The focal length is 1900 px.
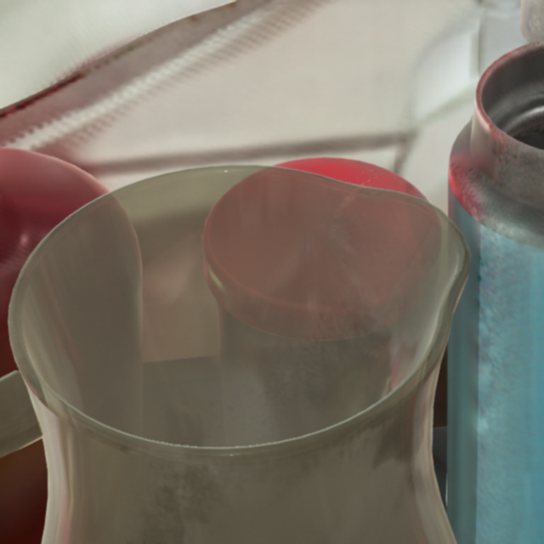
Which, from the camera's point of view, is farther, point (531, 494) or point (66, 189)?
point (66, 189)

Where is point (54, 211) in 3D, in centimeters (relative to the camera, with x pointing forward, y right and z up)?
(50.6, -5.8, 1.6)

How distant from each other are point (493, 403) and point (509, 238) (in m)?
0.053

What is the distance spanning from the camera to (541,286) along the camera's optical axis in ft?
1.416

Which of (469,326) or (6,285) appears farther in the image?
(6,285)

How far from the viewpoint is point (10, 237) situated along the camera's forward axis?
49.0 cm

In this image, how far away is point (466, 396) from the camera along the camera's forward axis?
1.551ft

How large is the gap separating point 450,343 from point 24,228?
114 millimetres

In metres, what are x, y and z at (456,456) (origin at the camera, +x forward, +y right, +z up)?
(0.493, 0.048, -0.048)

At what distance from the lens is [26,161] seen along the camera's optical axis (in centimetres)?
53.1

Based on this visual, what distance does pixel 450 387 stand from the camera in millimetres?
484

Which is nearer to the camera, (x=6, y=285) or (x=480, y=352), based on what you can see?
(x=480, y=352)

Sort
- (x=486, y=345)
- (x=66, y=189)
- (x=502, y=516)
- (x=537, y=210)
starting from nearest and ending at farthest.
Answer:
(x=537, y=210), (x=486, y=345), (x=502, y=516), (x=66, y=189)

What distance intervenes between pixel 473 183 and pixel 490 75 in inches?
1.06

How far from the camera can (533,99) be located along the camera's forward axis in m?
0.458

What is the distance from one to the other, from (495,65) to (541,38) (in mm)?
49

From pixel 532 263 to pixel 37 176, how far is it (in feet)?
0.510

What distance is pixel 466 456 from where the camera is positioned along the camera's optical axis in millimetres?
486

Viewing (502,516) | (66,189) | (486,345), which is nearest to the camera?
(486,345)

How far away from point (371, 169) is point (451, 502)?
9.7cm

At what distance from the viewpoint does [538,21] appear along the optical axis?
0.486 metres

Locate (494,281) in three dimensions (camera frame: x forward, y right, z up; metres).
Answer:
(0.439, 0.051, -0.002)

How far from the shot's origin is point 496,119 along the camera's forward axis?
1.484 feet
